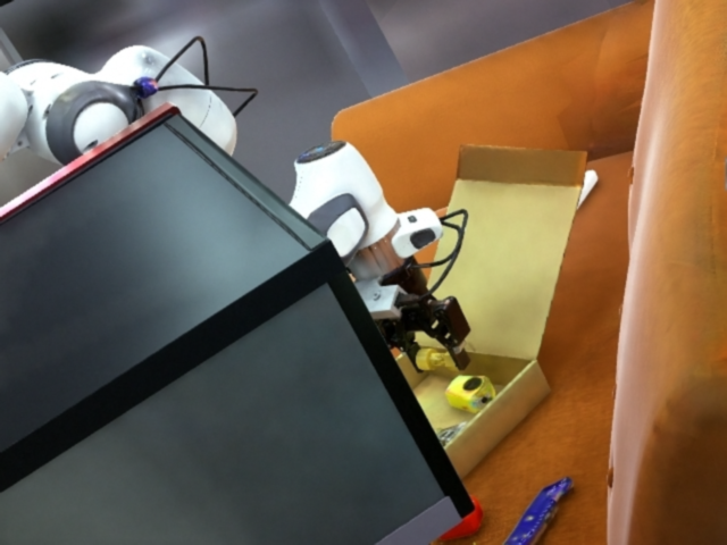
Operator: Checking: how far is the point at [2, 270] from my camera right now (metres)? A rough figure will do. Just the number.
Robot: 2.1
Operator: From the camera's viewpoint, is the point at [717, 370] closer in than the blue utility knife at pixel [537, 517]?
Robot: yes
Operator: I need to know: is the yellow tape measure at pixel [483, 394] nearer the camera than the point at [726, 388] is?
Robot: no
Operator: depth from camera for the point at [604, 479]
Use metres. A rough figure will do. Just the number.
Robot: 3.2
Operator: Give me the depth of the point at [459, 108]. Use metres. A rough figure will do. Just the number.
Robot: 4.1
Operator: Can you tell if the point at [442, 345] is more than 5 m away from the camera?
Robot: no
